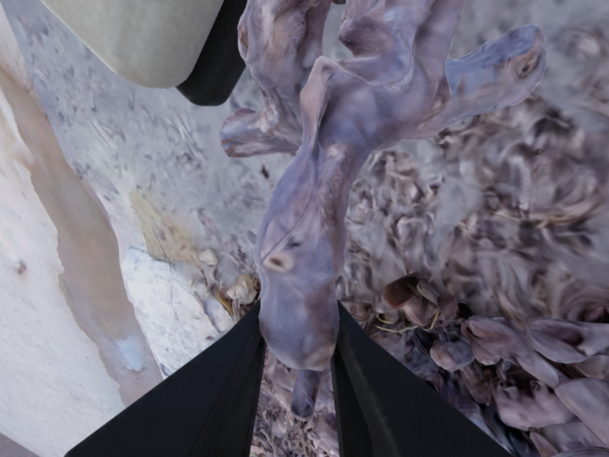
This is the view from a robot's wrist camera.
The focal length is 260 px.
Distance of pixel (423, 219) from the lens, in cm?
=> 35.6 centimeters
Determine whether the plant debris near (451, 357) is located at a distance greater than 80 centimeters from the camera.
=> no
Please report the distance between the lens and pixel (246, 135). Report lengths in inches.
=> 7.3 inches
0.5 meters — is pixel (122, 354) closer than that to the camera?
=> no
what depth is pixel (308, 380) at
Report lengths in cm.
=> 14.6 centimeters
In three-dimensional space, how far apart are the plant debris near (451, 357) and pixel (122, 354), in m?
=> 1.216 meters
